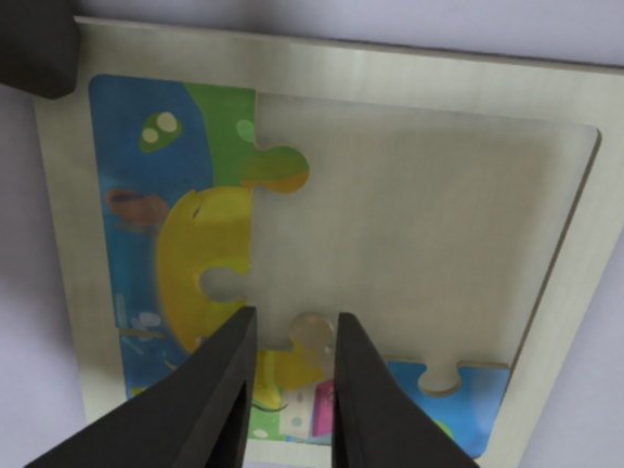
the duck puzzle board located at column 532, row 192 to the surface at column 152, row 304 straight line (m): 0.08
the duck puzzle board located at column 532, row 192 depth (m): 0.11
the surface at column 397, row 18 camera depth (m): 0.10
